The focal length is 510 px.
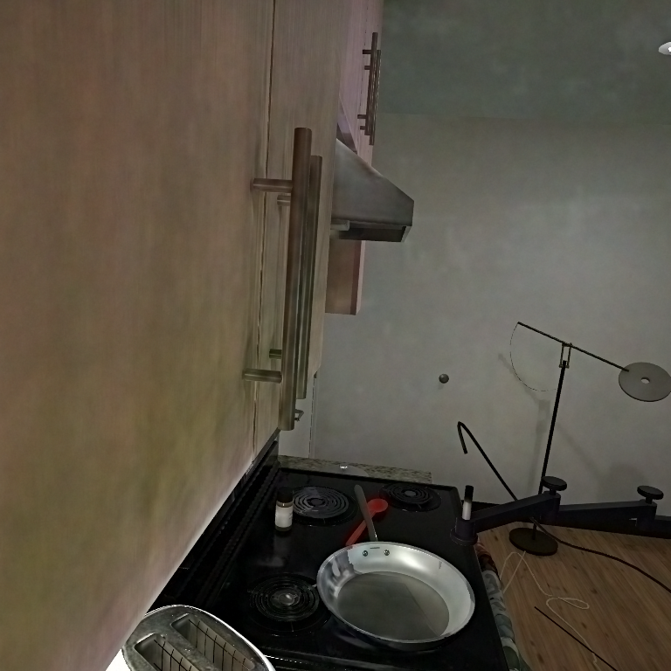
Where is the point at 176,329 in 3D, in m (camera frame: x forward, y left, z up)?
(0.245, 0.076, 0.003)

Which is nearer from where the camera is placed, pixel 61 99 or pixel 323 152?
pixel 61 99

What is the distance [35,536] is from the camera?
6.08 inches

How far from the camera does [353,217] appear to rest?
829 millimetres

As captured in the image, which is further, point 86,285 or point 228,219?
point 228,219

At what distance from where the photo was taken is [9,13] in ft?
0.418

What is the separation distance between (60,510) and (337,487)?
4.891ft

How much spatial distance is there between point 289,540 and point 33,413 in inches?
48.42

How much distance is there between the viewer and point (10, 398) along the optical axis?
139mm

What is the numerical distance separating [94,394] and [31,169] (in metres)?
0.078

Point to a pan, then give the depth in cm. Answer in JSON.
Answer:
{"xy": [401, 601], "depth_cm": 105.2}

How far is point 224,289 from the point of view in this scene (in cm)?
31.0

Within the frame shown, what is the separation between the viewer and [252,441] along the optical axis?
419 mm

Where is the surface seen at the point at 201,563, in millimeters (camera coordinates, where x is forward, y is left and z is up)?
(1018, 268, -456)

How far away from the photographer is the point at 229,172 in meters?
0.301

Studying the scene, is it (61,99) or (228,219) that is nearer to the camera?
(61,99)

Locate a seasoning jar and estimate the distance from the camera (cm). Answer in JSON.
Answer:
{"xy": [285, 508], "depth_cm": 130.1}

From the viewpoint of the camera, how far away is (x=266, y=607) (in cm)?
101.2

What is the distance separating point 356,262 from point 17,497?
4.837 ft
